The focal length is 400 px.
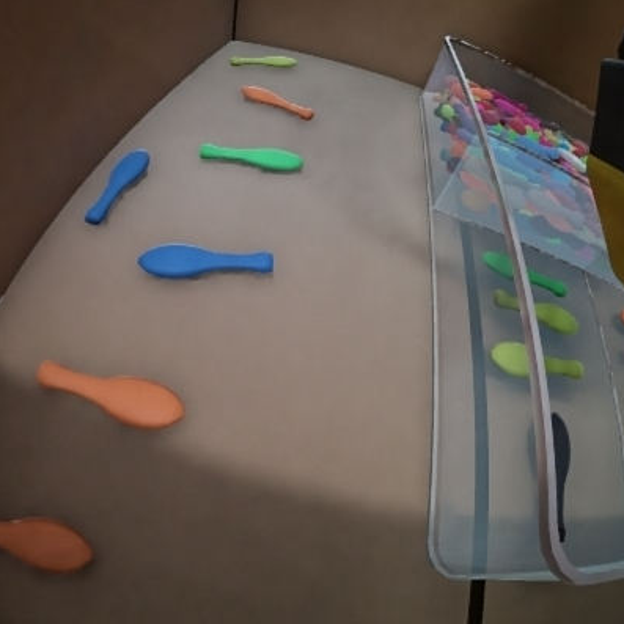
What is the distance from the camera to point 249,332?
127 mm

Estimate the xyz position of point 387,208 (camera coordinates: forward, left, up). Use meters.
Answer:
(0.176, -0.034, 0.048)

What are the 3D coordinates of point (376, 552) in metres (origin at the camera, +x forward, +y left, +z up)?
(0.097, -0.018, -0.068)

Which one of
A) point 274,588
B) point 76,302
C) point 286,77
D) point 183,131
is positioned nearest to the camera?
point 274,588

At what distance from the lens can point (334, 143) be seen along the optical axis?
0.197 m

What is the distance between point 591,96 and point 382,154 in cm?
21.2

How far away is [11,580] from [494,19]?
383 mm

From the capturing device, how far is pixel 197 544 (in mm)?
89

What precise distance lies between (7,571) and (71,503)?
1.22 inches

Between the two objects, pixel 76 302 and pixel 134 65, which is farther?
pixel 134 65

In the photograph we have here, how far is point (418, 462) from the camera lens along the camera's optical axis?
11.4cm

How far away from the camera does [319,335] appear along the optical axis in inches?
5.20

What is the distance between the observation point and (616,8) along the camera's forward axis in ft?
0.549

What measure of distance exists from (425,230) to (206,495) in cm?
14.1

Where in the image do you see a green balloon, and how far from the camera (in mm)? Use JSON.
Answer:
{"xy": [280, 161], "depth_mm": 172}

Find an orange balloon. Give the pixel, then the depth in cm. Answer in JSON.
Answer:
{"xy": [55, 554], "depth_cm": 7.4}

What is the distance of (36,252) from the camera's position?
0.126 meters

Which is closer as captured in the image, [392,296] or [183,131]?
[392,296]

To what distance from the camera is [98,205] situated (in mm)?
138
